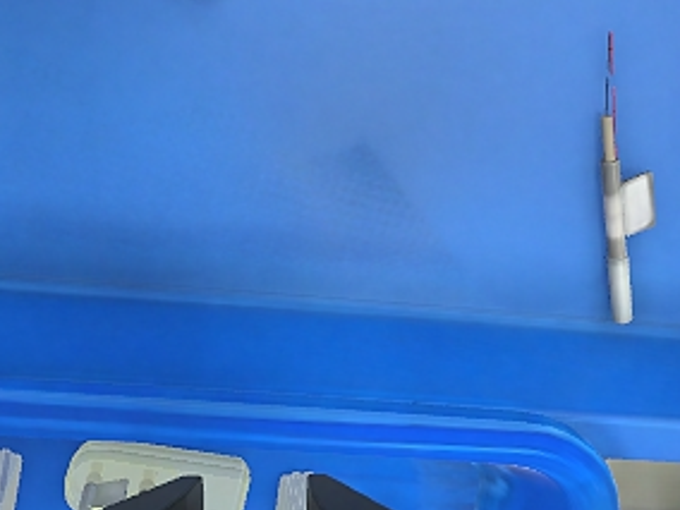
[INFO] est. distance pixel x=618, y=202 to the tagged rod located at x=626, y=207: 0.004 m
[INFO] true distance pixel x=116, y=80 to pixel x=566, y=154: 0.113 m
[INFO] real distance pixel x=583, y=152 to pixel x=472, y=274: 0.042 m
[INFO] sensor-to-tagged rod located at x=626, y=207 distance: 0.213 m
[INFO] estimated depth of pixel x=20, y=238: 0.200 m
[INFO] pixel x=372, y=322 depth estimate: 0.216 m
